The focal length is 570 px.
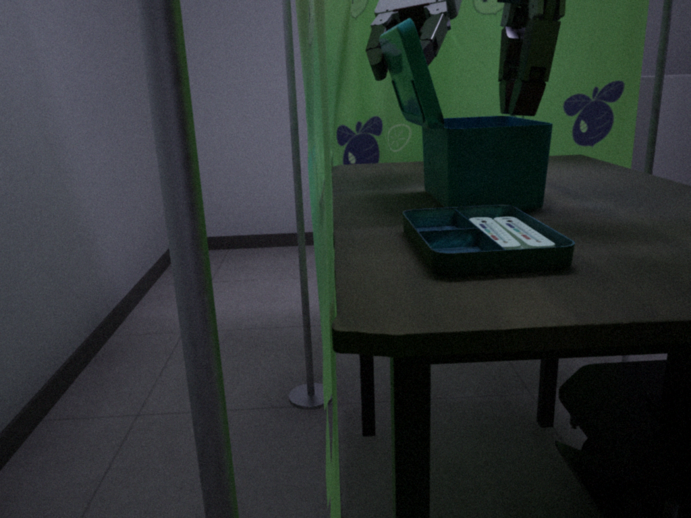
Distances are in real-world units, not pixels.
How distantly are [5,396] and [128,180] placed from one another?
128.8cm

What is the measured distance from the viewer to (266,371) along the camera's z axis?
1.971m

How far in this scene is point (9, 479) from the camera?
4.831ft

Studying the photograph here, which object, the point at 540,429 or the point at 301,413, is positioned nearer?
the point at 540,429

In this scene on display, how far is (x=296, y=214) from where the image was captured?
63.53 inches

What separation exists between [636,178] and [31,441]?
1682 millimetres

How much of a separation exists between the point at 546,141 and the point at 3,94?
1.514 metres

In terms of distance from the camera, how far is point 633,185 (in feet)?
3.448

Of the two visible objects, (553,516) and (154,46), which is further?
(553,516)

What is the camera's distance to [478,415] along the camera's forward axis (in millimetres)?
1668

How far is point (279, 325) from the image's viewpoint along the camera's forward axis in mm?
2339

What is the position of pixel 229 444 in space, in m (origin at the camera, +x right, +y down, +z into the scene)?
(-0.075, 0.121, 0.373)

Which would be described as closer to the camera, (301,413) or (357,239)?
(357,239)

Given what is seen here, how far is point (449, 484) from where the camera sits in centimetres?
139.0

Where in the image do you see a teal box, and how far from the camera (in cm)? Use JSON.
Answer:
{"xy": [496, 146], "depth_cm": 84.4}

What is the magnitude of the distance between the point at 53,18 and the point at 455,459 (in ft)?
6.266

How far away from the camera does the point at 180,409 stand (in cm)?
176.1

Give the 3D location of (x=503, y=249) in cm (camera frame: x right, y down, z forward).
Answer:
(16.9, -1.0, 61.2)
